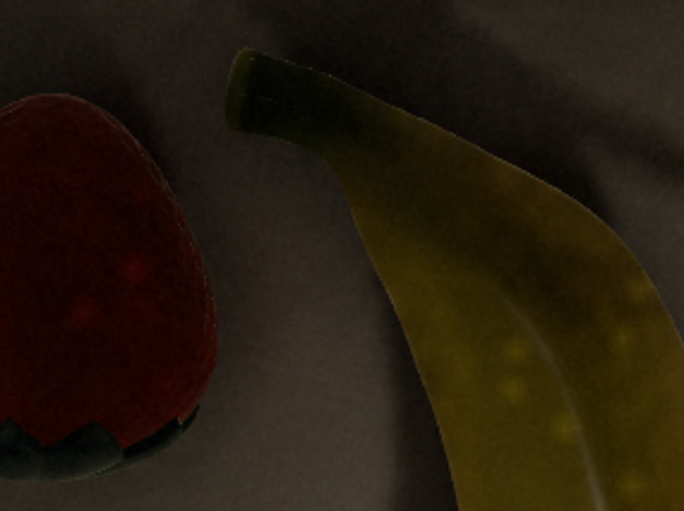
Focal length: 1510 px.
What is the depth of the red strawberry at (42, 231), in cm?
18.7
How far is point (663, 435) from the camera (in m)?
0.190
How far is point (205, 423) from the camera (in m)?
0.223
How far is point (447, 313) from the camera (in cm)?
18.6
